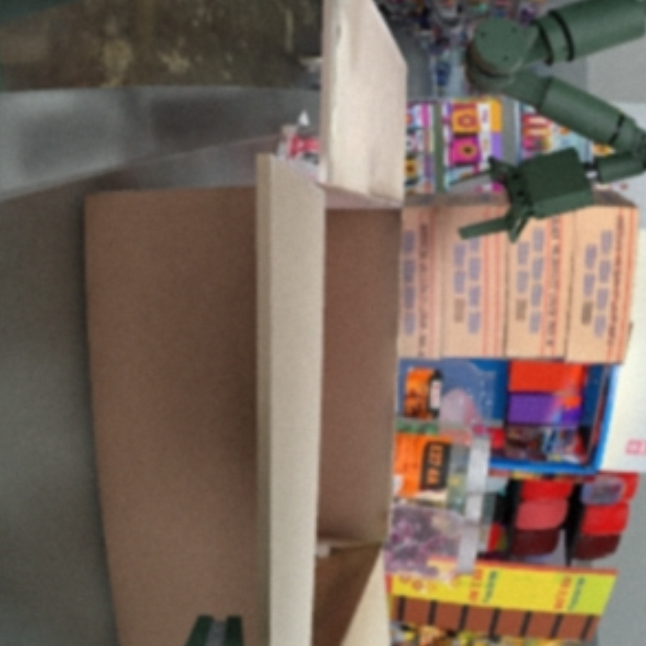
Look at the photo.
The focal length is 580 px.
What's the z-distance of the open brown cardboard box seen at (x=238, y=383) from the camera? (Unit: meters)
0.264 m
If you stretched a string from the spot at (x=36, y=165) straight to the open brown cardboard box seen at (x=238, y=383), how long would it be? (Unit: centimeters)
13.2 cm
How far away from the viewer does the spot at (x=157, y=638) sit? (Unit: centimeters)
30.6 cm
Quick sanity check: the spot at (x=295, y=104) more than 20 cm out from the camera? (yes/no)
yes
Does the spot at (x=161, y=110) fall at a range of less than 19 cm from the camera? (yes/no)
no
